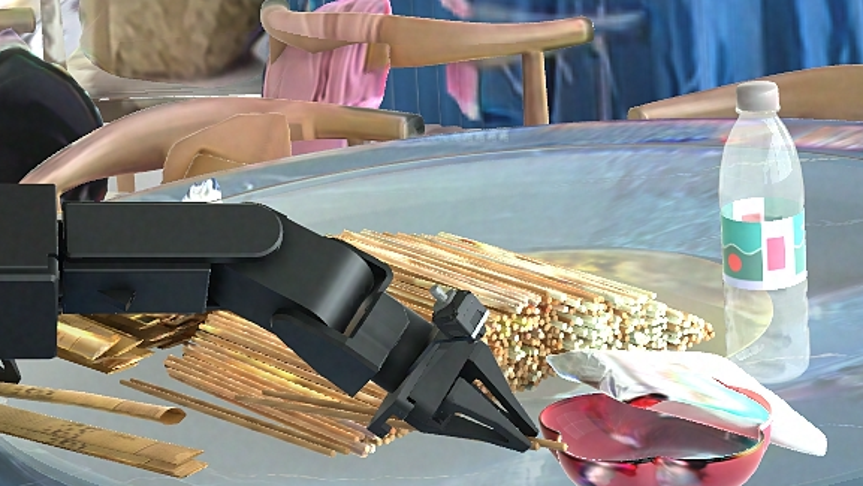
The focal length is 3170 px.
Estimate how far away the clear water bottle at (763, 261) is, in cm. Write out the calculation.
Physical span ≈ 21.7 cm
Endpoints: (758, 112), (768, 384)
Span in pixels = √((768 − 758)² + (384 − 112)²) = 272 px
Depth = focal length × physical span / span in pixels = 3170 × 21.7 / 272 = 252.9 cm
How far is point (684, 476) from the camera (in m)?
2.255
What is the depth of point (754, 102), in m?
2.451
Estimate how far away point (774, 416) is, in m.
2.335
